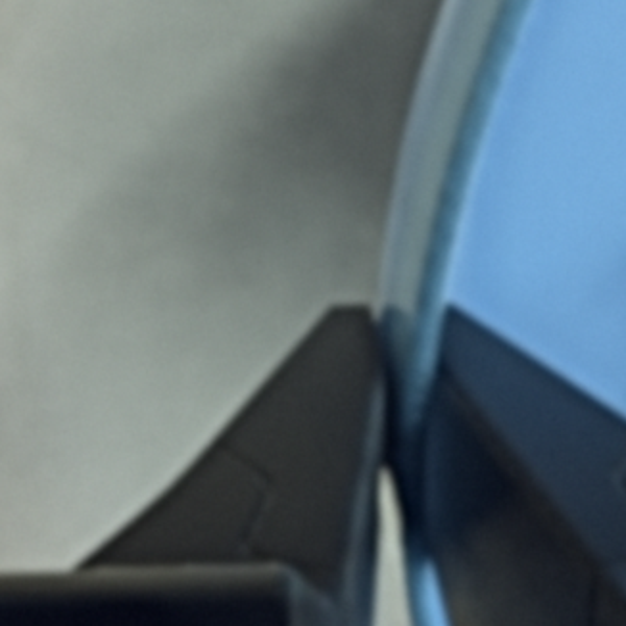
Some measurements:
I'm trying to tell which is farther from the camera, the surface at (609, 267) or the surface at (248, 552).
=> the surface at (609, 267)
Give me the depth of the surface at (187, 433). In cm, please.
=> approximately 19.0 centimetres
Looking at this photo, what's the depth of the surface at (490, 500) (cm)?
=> approximately 8.2 centimetres
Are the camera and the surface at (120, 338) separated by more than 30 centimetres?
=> no
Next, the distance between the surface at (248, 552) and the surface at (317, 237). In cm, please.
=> approximately 12.3 centimetres
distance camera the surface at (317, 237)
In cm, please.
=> approximately 18.6 centimetres
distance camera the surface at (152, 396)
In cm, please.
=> approximately 18.4 centimetres
